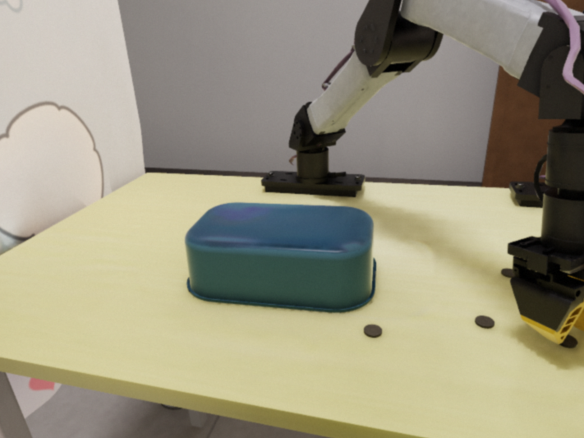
is the blue storage box at (328, 241) further away than 40 inches from cam
Return a boolean. -> False
is pixel (136, 182) more distant from the lens than pixel (187, 421)
Return a boolean. -> False
delta depth pixel (399, 311) vs pixel (557, 276)? -> My estimate is 3.9 inches.
